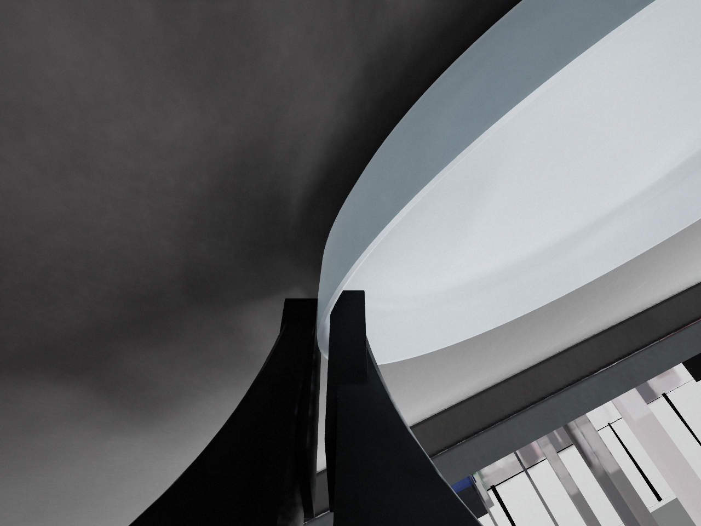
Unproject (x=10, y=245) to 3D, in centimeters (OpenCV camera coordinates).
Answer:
(-6.0, -0.3, 9.2)

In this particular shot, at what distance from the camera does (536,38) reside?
0.239ft

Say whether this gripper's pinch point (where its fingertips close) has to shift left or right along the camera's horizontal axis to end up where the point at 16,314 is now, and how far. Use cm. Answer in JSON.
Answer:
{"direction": "left", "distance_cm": 6.4}

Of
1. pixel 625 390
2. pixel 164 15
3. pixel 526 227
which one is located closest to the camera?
pixel 164 15

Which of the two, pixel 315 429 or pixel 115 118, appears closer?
pixel 115 118

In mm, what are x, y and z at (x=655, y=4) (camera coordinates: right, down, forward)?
(37, -32, 63)

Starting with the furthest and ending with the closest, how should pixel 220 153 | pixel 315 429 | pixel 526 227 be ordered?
1. pixel 526 227
2. pixel 315 429
3. pixel 220 153

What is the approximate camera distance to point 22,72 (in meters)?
0.067

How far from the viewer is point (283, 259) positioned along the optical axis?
0.141 meters

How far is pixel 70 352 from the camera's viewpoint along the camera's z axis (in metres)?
0.132

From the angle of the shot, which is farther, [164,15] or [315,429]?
[315,429]

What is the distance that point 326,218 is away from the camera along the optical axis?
0.434 ft

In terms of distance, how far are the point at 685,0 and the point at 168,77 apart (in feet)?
0.333

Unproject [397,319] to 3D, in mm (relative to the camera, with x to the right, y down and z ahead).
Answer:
(18, 22, 199)

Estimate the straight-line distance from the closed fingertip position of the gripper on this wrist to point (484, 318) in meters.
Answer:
0.106

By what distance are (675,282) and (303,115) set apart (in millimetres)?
666

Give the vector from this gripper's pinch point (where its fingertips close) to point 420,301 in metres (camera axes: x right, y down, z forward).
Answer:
(0.035, 0.004, 0.062)

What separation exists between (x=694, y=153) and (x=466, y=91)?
0.552 feet

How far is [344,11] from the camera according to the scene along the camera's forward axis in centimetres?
8.1

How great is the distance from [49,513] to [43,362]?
0.172 meters

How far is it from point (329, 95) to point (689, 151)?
0.551 ft

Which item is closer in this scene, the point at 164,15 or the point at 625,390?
the point at 164,15

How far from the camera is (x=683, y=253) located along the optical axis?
45.5cm

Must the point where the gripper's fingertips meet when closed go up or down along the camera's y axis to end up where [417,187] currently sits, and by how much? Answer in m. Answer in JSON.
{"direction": "up", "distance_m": 0.024}

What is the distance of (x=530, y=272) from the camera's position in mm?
233

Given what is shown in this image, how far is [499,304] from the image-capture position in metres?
0.231

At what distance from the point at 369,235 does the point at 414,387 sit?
35.1 cm
